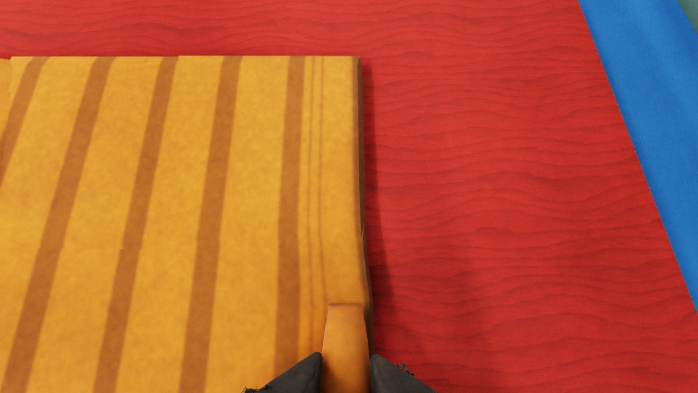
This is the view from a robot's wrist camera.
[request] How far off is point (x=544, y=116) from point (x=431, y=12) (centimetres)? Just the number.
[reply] 6.8
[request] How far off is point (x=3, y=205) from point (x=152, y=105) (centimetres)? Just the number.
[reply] 5.9
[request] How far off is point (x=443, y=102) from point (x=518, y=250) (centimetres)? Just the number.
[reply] 6.5
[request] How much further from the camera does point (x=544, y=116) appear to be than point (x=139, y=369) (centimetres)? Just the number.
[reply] 4.3
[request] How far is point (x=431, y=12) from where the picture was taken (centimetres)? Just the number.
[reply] 18.2
